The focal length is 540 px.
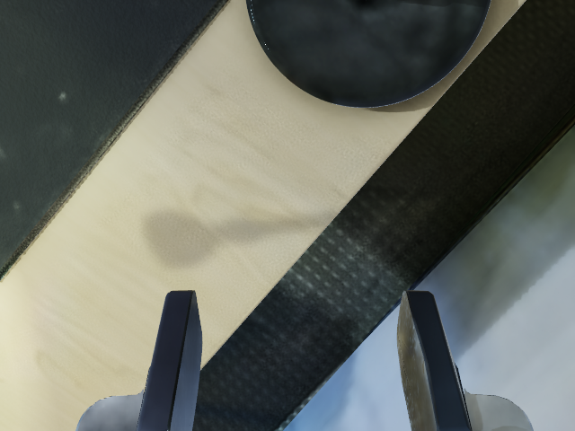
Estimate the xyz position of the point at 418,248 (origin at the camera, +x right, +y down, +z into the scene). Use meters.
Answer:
(0.268, 0.067, 1.113)

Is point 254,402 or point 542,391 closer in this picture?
point 542,391

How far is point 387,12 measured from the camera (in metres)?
0.266

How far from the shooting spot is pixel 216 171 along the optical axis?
1.035ft

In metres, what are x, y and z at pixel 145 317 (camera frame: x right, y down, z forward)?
(-0.089, 0.064, 0.341)

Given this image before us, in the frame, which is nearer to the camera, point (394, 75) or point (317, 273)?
point (394, 75)

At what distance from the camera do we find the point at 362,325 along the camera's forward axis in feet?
3.802

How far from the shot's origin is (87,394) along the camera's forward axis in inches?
14.05

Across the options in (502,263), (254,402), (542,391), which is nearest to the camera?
(542,391)

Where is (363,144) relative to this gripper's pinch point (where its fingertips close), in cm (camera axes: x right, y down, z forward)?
(3.9, -6.3, 16.5)

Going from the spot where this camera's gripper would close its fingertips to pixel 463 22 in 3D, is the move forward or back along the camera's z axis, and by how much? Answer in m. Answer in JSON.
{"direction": "forward", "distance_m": 0.125}

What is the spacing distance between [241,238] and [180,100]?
87 mm

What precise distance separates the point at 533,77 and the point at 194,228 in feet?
2.991

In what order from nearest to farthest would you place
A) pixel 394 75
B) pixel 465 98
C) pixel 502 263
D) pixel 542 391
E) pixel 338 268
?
pixel 394 75, pixel 542 391, pixel 502 263, pixel 465 98, pixel 338 268

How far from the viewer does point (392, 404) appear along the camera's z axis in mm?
873

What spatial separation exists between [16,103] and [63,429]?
0.214 meters

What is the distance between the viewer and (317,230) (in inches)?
12.53

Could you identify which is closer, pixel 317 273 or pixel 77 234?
pixel 77 234

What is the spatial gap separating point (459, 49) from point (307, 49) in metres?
0.075

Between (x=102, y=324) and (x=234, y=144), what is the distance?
144mm

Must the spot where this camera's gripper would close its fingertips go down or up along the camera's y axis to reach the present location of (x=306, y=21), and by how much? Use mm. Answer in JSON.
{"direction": "up", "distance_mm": 119}

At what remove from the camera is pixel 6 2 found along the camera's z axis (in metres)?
0.301

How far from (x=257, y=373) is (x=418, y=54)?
3.400 ft

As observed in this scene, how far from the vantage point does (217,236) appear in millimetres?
324

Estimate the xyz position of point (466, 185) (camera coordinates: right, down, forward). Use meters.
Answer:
(0.355, -0.060, 1.078)

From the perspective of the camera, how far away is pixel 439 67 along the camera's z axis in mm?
270

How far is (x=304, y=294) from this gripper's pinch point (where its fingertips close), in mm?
1025
